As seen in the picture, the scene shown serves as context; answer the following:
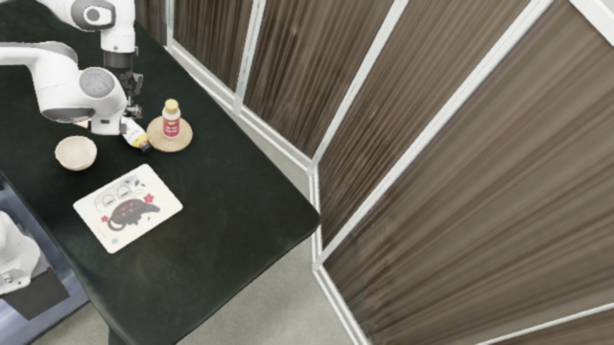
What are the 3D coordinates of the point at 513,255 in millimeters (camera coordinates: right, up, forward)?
(518, -208, 1128)

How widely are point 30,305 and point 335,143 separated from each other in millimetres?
1361

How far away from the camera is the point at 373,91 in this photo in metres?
1.727

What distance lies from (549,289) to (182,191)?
1.111m

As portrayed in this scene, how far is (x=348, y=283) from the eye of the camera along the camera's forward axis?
197.1cm

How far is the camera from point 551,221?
100.6 cm

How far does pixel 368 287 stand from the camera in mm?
1826

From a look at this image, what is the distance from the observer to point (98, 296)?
1288mm

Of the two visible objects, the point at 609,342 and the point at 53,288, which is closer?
the point at 609,342

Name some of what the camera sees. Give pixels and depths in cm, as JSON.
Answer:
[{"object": "round bowl", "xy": [71, 151], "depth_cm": 147.2}, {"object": "magenta latte bottle", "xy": [173, 124], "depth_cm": 151.4}, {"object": "round woven coaster", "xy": [181, 143], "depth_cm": 159.5}]

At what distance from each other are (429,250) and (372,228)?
0.289 m

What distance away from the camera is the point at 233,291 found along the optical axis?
139.4 cm

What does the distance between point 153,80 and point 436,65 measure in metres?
1.046

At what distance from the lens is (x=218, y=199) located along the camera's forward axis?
60.41 inches

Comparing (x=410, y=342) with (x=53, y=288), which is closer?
(x=53, y=288)

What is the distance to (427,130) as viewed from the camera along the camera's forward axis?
1268 millimetres

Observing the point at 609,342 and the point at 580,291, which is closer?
the point at 609,342

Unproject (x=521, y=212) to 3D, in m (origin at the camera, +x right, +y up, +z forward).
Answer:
(0.509, -0.095, 1.069)
